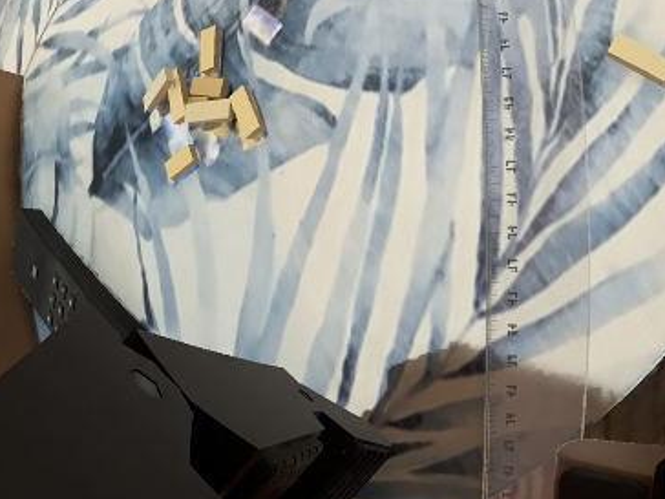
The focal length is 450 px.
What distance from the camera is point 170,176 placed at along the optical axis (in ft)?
0.56

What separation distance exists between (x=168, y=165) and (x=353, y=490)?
13.5 cm

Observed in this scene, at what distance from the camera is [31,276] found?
8.38 inches

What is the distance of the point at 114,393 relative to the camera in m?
0.03

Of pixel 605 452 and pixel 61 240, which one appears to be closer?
pixel 605 452

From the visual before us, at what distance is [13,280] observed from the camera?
0.782 feet

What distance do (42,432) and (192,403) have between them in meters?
0.02

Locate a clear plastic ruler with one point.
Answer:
(525, 72)

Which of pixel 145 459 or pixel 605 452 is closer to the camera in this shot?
pixel 145 459

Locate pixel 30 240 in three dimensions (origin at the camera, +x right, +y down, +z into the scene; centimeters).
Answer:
(-16.9, 0.1, 21.3)

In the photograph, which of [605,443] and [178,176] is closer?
[605,443]

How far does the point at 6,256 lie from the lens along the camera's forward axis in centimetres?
23.6

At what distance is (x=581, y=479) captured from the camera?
0.256 feet

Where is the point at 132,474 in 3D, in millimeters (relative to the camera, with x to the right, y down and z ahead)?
(-15, 16, 27)

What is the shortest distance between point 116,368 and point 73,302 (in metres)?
0.18

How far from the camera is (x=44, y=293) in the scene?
20.6cm

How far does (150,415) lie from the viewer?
3.6cm
